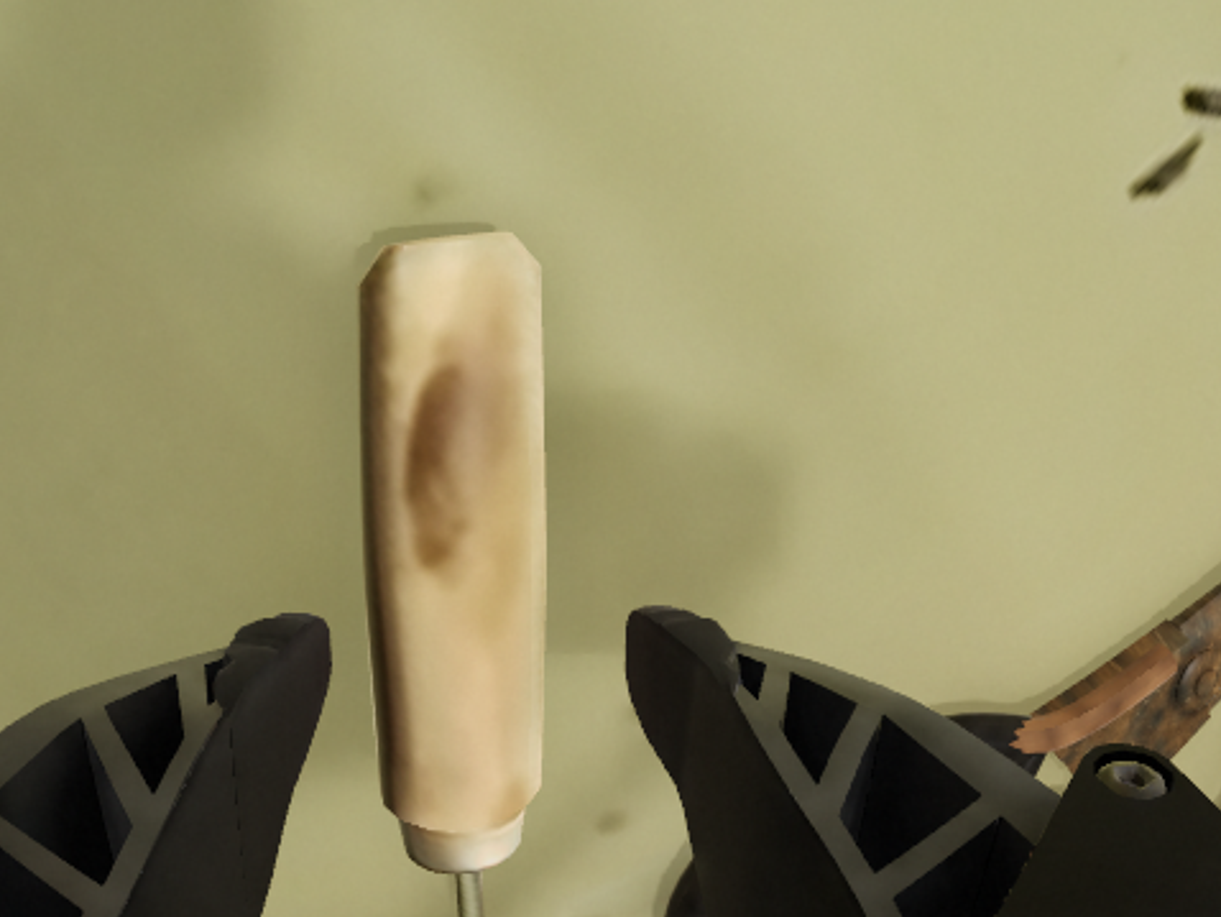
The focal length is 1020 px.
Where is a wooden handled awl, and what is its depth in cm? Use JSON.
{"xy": [461, 379], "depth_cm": 11.6}
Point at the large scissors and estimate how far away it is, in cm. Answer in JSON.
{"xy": [1194, 670], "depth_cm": 15.0}
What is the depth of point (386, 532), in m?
0.124
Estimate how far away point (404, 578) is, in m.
0.123
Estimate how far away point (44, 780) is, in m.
0.074
